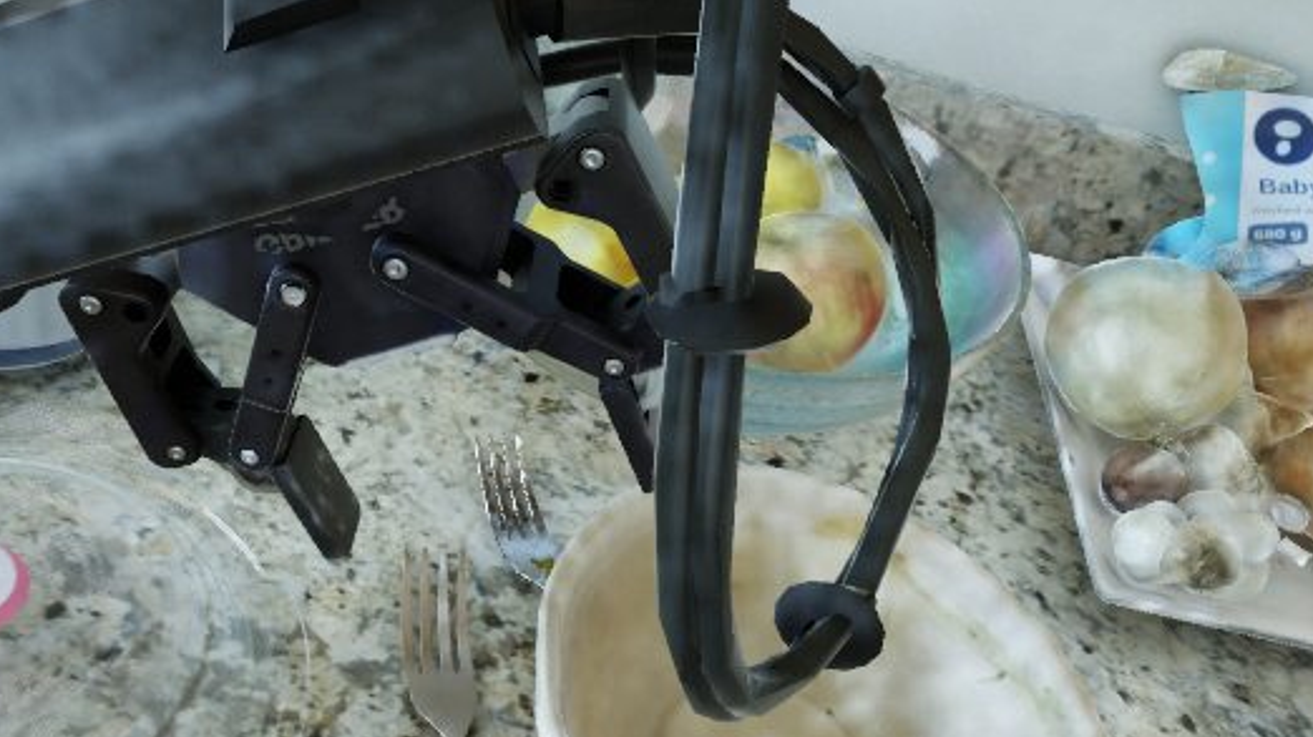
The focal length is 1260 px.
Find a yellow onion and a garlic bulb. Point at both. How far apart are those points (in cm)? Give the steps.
Yellow onion: at (1105, 360), depth ≈ 59.2 cm
Garlic bulb: at (1236, 557), depth ≈ 53.6 cm
Offset in the image plane ≈ 9.2 cm
Depth offset = 59.2 - 53.6 = 5.6 cm
Straight-line distance = √(offset in the image plane² + depth offset²) = √(9.2² + 5.6²) = 10.8 cm
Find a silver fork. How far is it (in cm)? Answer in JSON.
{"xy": [529, 564], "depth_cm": 50.4}
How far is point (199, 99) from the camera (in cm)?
16.9
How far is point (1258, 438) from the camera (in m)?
0.603
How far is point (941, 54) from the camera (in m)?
0.706
